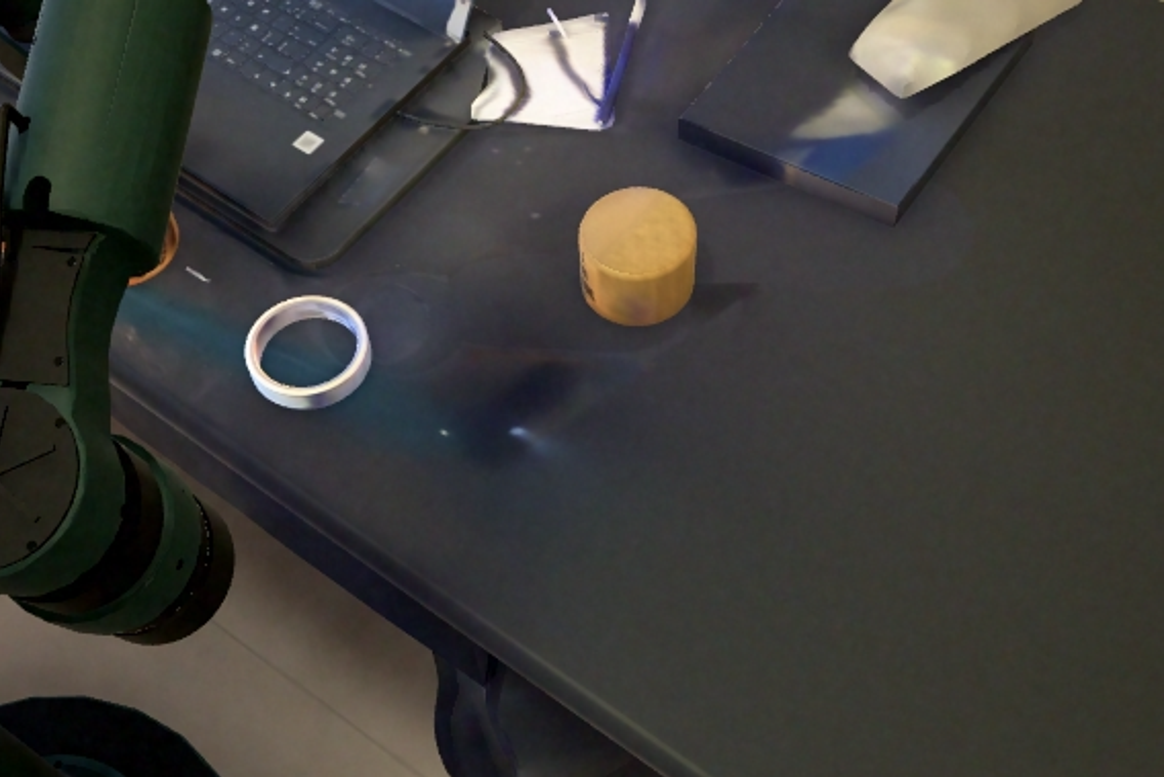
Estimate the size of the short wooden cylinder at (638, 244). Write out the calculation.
Actual size ≈ 10.3 cm
Edges: (638, 187), (638, 325)
Apparent size = 325 - 187 = 138 px
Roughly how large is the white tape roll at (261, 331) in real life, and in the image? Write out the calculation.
Actual size ≈ 9.5 cm
Edges: (245, 352), (370, 352)
Apparent size = 370 - 245 = 125 px
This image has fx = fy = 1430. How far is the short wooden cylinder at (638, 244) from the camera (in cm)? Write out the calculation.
Distance from the camera = focal length × actual size / apparent size = 1430 × 10.3 / 138 = 106.7 cm
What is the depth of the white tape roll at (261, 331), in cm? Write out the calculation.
Distance from the camera = focal length × actual size / apparent size = 1430 × 9.5 / 125 = 108.7 cm
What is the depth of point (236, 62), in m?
1.207
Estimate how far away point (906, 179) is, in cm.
110.4
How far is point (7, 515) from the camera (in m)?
0.514
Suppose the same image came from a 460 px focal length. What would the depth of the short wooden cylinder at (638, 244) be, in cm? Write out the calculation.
Distance from the camera = focal length × actual size / apparent size = 460 × 10.3 / 138 = 34.3 cm
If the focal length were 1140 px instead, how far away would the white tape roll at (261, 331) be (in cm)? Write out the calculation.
Distance from the camera = focal length × actual size / apparent size = 1140 × 9.5 / 125 = 86.6 cm
